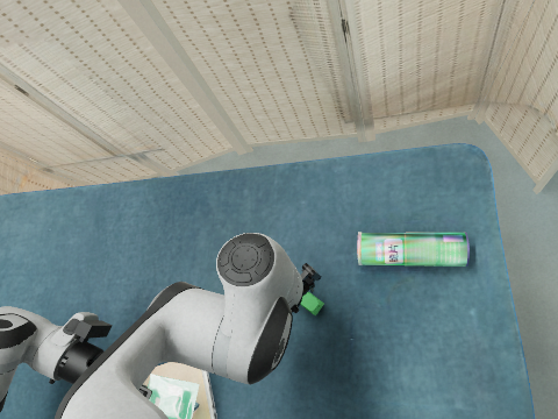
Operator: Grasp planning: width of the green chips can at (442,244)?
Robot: around 6.4 centimeters
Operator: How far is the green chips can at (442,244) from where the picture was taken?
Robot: around 76.9 centimeters
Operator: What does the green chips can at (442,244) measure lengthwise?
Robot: around 20.1 centimeters
